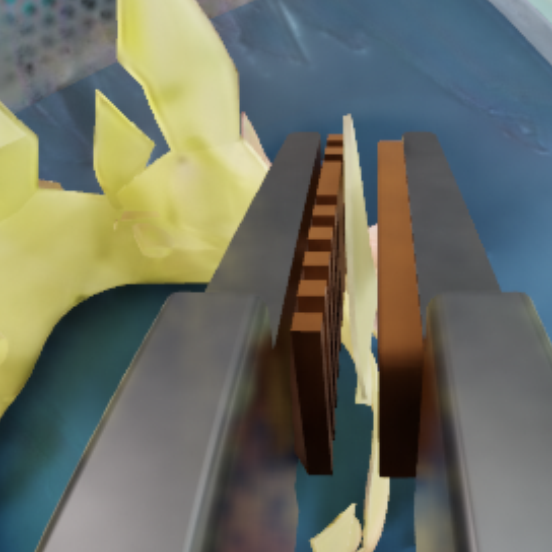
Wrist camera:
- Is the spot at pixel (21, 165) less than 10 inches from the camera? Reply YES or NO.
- YES
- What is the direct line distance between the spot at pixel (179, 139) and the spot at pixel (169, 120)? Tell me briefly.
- Approximately 0.3 inches.
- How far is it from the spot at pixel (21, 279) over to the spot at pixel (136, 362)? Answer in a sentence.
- I'd say 6.8 inches.
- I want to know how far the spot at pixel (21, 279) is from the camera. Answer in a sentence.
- I'd estimate 7.4 inches.
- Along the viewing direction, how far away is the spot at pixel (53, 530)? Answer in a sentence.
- It's roughly 0.9 inches from the lens.
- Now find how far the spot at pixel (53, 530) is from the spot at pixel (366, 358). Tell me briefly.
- Best guess: 2.3 inches.
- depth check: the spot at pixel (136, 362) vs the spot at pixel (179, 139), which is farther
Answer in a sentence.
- I think the spot at pixel (179, 139).
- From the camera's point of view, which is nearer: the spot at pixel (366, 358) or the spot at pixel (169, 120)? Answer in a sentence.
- The spot at pixel (366, 358) is nearer.
